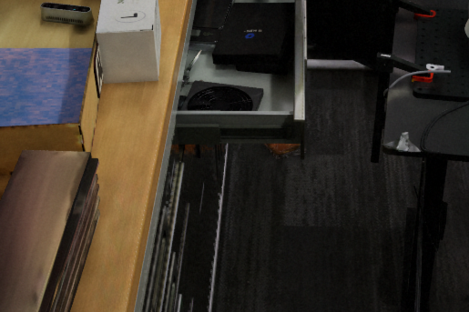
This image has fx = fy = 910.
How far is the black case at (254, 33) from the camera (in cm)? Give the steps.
Real size ≈ 13.1 cm
Edge pixels: (220, 33), (290, 33)
Apparent size = 290 - 220 = 70 px
Distance = focal length * real size / apparent size = 910 * 13.1 / 70 = 170.3 cm
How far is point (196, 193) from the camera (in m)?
1.724
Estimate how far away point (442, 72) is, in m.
1.641
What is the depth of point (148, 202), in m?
1.160
